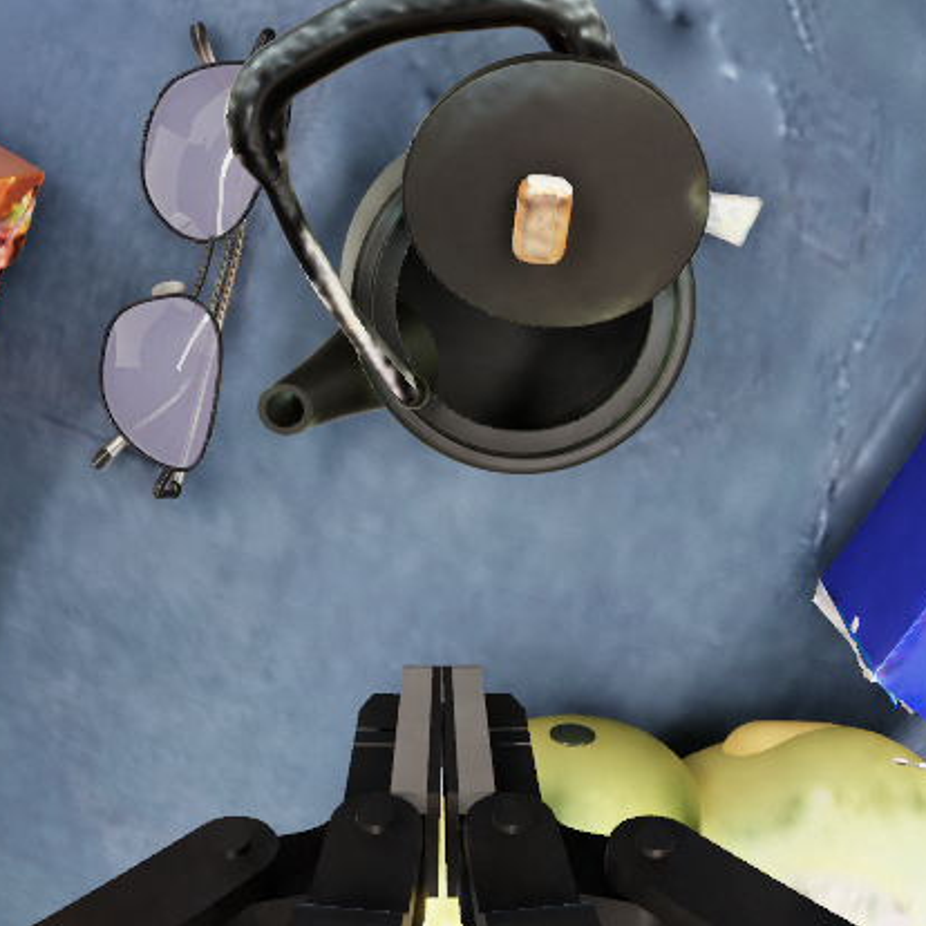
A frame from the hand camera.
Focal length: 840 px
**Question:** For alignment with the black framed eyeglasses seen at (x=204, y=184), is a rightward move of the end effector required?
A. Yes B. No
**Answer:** B

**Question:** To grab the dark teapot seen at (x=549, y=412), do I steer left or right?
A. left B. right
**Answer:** B

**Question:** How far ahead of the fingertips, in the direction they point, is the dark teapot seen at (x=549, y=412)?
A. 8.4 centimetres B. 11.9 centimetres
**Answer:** B

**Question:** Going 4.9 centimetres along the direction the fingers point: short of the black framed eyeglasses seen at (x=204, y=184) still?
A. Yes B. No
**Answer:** A

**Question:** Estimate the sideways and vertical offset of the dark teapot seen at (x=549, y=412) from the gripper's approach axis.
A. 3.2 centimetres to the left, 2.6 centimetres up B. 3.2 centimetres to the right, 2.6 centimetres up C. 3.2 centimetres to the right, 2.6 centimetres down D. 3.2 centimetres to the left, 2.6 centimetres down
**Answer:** B

